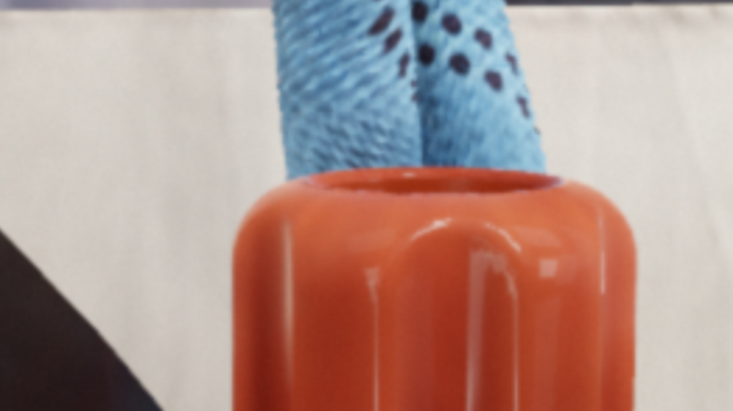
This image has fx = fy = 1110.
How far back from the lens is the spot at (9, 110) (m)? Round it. 0.17 meters
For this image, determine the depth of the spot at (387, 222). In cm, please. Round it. 7 centimeters
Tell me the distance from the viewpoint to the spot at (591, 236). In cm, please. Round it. 7 centimeters
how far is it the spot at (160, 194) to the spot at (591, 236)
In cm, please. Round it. 11 centimeters
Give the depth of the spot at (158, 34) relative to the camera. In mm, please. 182 millimeters
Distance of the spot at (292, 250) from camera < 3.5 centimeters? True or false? False
